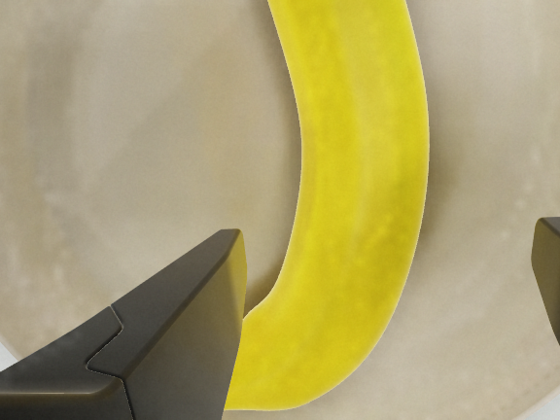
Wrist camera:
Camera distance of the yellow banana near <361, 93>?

Somewhere near 5.5 inches.

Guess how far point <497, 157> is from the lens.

Somewhere near 7.0 inches.

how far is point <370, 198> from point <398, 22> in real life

1.7 inches

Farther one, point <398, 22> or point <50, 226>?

point <50, 226>

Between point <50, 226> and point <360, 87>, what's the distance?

About 4.6 inches, straight-line.

